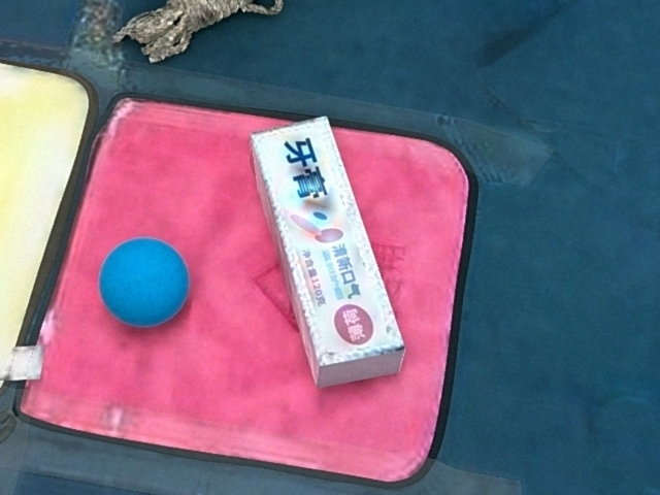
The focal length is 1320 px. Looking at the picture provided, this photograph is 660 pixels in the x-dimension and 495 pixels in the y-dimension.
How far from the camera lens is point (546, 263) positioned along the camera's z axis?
97.0 centimetres

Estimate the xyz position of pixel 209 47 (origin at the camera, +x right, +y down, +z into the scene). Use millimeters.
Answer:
(-96, -160, 1054)

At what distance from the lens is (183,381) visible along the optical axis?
909mm

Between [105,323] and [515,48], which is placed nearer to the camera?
[105,323]

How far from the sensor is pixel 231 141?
1.006 meters

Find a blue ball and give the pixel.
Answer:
(149, 278)

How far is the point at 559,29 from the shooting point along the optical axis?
1.077 m

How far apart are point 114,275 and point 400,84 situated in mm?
296

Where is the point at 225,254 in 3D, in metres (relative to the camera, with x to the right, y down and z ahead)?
(-0.076, 0.005, 0.958)

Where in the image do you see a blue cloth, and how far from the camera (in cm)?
[51,71], 102.7 cm

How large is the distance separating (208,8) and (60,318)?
0.281m

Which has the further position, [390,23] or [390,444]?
[390,23]

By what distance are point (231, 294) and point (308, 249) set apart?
0.225 feet

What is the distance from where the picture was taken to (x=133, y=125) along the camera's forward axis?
3.313 ft

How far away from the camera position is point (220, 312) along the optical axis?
0.935 m

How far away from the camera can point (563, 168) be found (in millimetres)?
1011

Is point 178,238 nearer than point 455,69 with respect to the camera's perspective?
Yes

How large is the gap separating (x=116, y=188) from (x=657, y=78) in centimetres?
43.8

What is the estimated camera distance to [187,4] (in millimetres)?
1039
